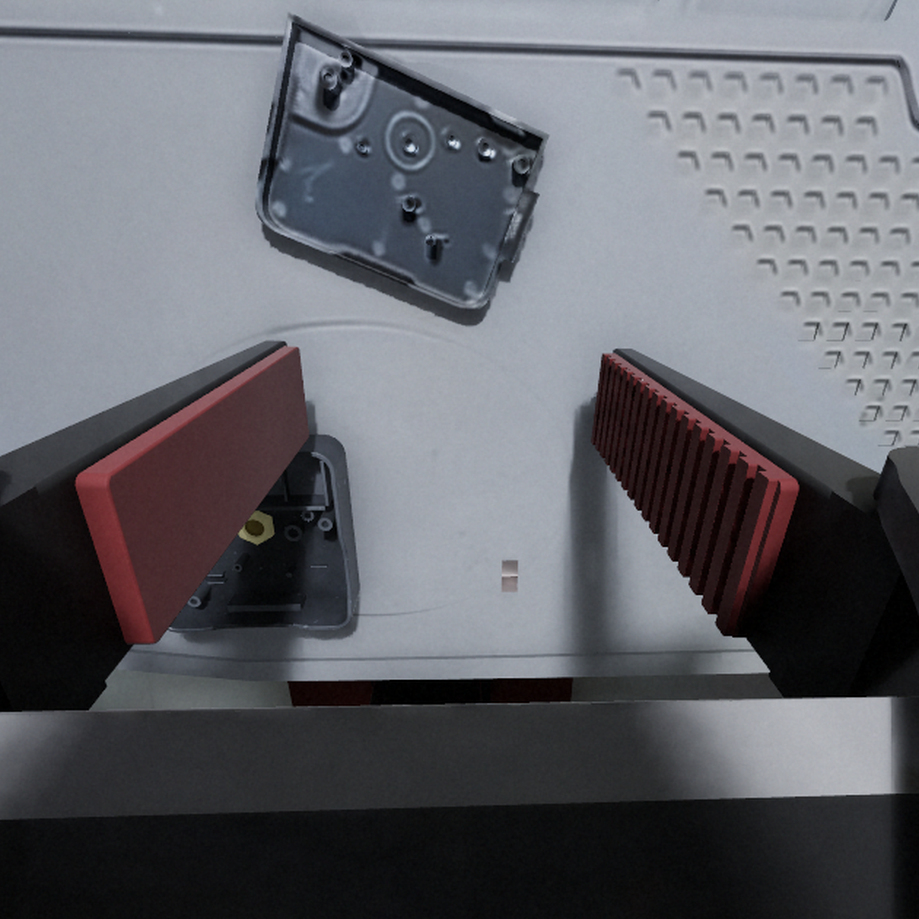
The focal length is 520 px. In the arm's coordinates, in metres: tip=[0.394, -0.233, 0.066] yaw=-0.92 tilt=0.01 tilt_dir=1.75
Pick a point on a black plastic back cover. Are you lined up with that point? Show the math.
Black plastic back cover: pixel (396, 133)
Spot straight below the gripper: (453, 372)
Error right in the picture: about -0.013 m
Error up in the picture: about 0.054 m
Picture right, in the arm's axes = (cos(yaw), sin(yaw)) = (cos(-0.92), sin(-0.92)) = (0.606, -0.796)
Picture up, in the arm's axes = (-sin(yaw), cos(yaw)) = (0.796, 0.606)
Move = error right * picture right + error up * picture up = -0.013 * (0.606, -0.796) + 0.054 * (0.796, 0.606) = (0.035, 0.043) m
New position = tip + move = (0.394, -0.233) + (0.035, 0.043) = (0.429, -0.190) m
Length of the move = sqrt(0.035^2 + 0.043^2) = 0.055 m
Lined up (within 0.02 m)? 0.055 >= 0.02, so no
